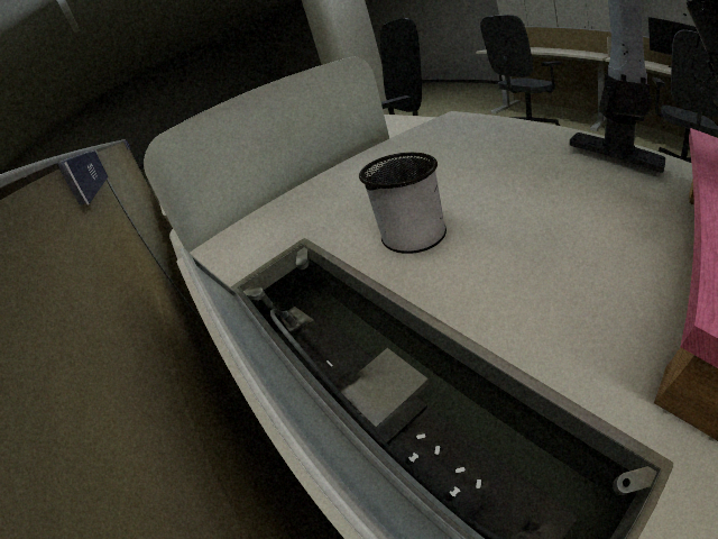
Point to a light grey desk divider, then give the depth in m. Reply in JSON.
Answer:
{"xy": [255, 151], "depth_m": 0.564}

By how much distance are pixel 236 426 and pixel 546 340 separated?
1.104 ft

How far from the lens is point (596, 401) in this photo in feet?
0.61

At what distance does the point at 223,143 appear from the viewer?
51.9 cm

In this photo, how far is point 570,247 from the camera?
1.045 ft

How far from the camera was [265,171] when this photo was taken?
593 millimetres

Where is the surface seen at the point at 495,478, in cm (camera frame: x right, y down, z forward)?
(12.8, 19.7, 23.8)

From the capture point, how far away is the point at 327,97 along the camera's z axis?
607 mm

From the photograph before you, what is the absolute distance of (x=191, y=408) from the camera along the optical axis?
22.8 centimetres

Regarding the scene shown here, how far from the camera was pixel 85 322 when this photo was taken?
0.14 m

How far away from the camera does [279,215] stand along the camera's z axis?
0.56 m

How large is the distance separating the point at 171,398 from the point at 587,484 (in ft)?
1.26

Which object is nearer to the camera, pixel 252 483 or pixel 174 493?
pixel 174 493

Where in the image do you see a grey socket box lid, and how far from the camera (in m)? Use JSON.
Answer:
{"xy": [388, 508], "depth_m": 0.142}

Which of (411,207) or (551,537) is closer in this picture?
(551,537)

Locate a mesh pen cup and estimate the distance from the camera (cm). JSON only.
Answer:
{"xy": [390, 199], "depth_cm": 34.0}

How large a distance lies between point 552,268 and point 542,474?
0.22 metres

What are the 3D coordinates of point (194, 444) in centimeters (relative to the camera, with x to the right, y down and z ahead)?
(-11.5, 12.2, 18.1)

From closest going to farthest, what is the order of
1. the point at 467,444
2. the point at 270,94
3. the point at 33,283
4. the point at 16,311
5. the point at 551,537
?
the point at 16,311 < the point at 33,283 < the point at 551,537 < the point at 467,444 < the point at 270,94

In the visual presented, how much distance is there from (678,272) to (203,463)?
49.2 centimetres
